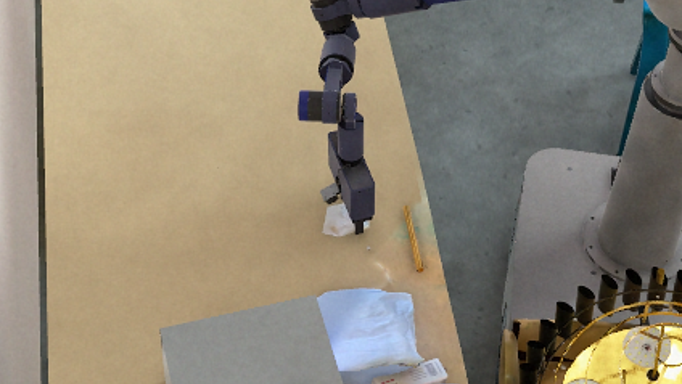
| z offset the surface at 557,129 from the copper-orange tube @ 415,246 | 1.34 m |
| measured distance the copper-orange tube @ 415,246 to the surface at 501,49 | 1.65 m |
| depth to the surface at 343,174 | 2.55 m |
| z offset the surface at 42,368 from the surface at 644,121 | 0.45 m |
